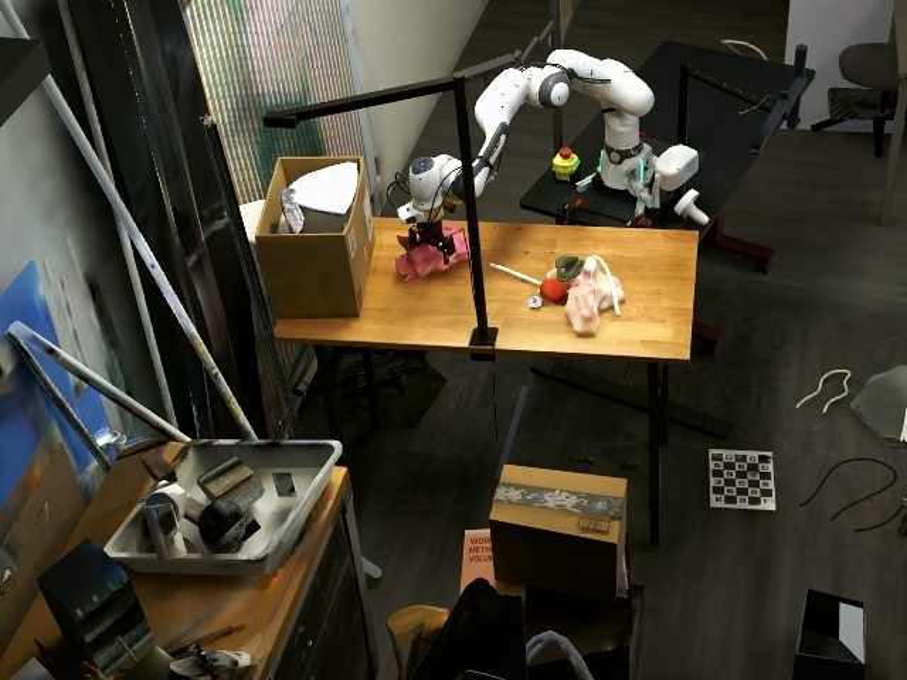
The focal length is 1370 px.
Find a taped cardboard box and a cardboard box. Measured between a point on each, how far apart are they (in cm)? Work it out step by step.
Taped cardboard box: pixel (551, 536), depth ≈ 347.9 cm
Cardboard box: pixel (333, 278), depth ≈ 394.7 cm
Gap in the image plane ≈ 90.3 cm
Depth gap = 394.7 - 347.9 = 46.8 cm
Straight-line distance = √(gap in the image plane² + depth gap²) = √(90.3² + 46.8²) = 101.7 cm
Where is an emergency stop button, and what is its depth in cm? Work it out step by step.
Location: (566, 173)
Edges: (566, 147), (566, 183)
Apparent span = 183 - 147 = 36 px
Actual span ≈ 12.0 cm
Depth = focal length × actual span / apparent span = 1370 × 12.0 / 36 = 456.7 cm
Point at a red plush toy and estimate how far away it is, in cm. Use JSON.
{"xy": [553, 296], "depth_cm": 399.5}
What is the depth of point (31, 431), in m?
3.36
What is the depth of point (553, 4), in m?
4.57
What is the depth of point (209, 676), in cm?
303.6
